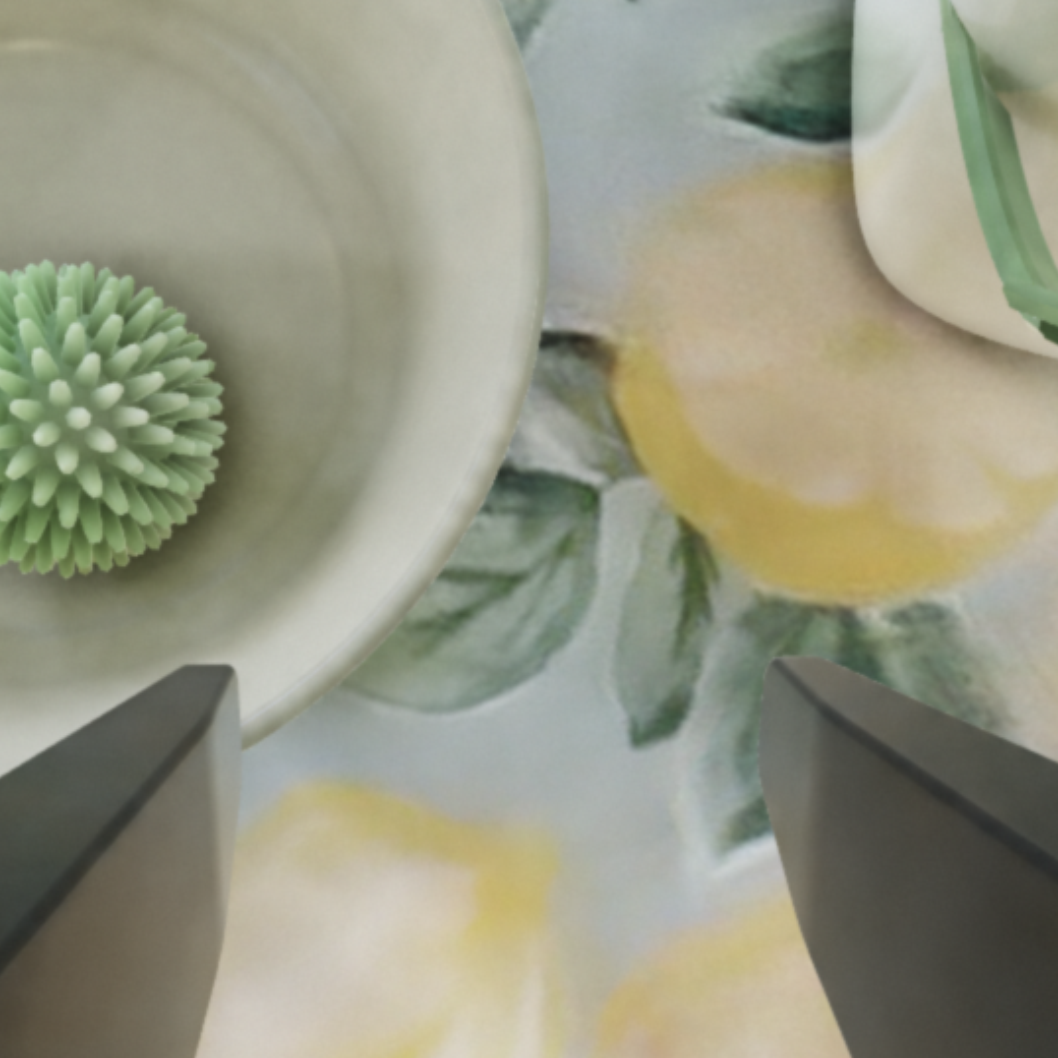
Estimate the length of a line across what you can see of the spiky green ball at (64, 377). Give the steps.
True size: about 4.2 cm
Endpoints: (47, 572), (75, 265)
Apparent size = sqrt((75 - 47)^2 + (572 - 265)^2) = 308 px
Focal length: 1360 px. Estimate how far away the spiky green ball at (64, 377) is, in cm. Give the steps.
Distance = focal length * true size / apparent size = 1360 * 4.2 / 308 = 18.5 cm
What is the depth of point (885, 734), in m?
0.087
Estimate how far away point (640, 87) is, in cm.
23.5
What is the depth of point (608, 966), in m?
0.212
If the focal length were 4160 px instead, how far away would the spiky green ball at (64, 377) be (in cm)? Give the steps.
Distance = focal length * true size / apparent size = 4160 * 4.2 / 308 = 56.7 cm
